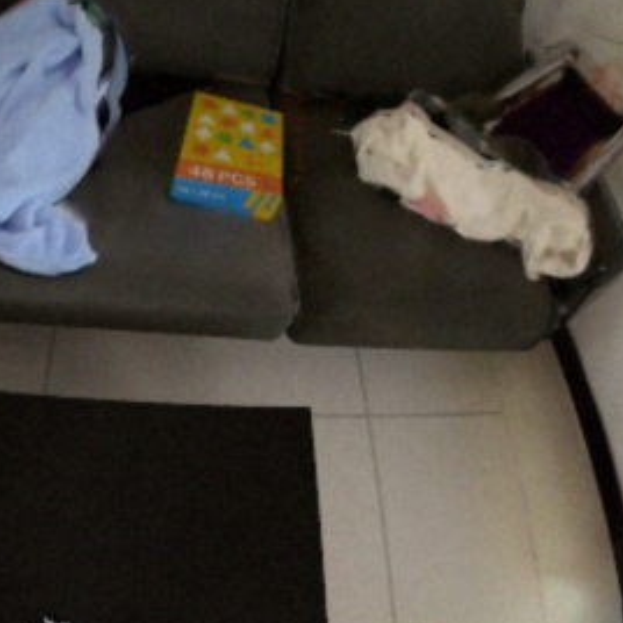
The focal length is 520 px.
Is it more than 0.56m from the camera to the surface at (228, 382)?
Yes.

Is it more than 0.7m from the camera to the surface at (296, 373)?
Yes.

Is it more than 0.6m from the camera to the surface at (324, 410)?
Yes.

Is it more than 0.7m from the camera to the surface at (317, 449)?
Yes.

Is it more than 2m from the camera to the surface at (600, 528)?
No.

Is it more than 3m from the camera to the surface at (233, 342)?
No.

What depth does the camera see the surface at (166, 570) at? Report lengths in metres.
0.57m.

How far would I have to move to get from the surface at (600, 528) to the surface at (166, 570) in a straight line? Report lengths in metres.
1.35m.

